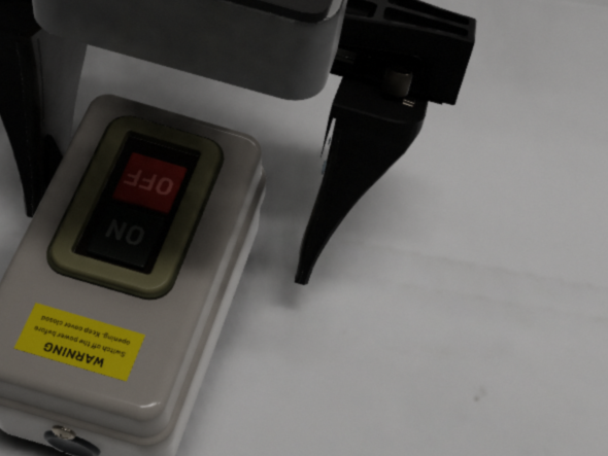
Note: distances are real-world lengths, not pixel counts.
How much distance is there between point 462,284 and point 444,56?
98 millimetres

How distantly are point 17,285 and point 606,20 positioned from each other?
0.870 ft

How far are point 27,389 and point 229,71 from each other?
10.6 centimetres

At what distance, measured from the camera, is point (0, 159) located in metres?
0.343

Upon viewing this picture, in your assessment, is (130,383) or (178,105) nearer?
(130,383)

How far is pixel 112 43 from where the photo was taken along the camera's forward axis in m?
0.196

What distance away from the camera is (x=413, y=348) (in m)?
0.320

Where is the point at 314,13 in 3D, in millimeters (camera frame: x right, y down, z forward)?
(2, -38, 179)

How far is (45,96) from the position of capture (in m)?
0.287

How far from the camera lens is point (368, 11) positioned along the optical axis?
10.60 inches

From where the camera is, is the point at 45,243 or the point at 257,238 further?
the point at 257,238

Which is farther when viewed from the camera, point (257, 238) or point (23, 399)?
point (257, 238)

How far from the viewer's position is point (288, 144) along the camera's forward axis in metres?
0.357

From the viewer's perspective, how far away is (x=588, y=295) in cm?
33.6

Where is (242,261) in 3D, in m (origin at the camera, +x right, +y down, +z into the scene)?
(-0.019, 0.011, 0.314)

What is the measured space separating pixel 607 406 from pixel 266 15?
19.6 cm

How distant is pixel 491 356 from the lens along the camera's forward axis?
0.321 metres
